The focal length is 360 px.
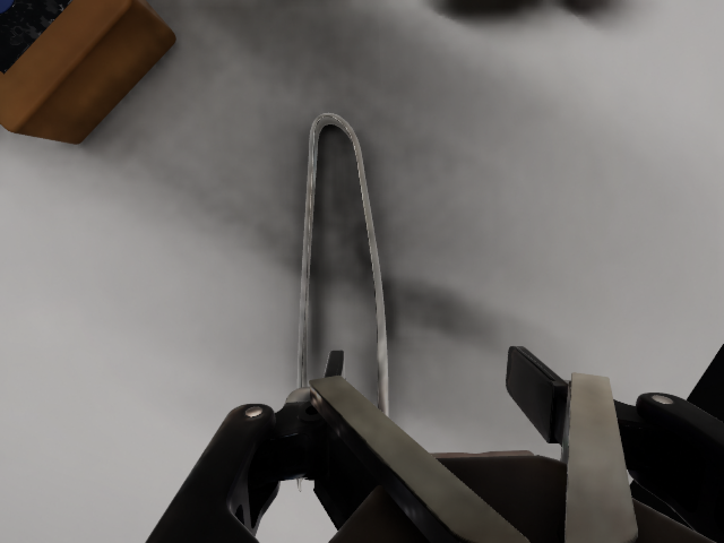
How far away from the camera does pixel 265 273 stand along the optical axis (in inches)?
8.84

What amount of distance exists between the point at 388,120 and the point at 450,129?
0.037 metres

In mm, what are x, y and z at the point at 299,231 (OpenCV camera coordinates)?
(-39, -25, 219)

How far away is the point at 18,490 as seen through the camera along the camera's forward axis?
25.6 centimetres

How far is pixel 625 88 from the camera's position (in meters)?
0.204

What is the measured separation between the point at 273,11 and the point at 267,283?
15.3cm

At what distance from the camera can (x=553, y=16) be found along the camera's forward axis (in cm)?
19.6

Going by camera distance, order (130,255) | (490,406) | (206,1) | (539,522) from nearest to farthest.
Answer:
(539,522) < (206,1) < (130,255) < (490,406)

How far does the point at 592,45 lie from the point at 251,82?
19.2 centimetres

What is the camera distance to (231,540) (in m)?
0.068

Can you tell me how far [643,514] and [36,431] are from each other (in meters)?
0.337

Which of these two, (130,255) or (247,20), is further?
(130,255)

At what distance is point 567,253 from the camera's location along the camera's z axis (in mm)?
223

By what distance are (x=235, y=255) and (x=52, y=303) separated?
0.405ft

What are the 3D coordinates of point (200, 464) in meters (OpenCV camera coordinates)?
(-0.039, 0.047, 0.087)

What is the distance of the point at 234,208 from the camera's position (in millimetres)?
217

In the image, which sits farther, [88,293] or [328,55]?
[88,293]

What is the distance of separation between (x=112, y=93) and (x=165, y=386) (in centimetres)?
18.0

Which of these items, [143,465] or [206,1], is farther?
[143,465]

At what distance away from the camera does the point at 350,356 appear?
9.30 inches

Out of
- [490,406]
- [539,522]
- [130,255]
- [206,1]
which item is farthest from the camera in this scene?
[490,406]

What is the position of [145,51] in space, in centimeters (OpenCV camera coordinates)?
(-11.3, -11.5, 18.6)

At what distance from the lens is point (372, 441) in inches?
3.19
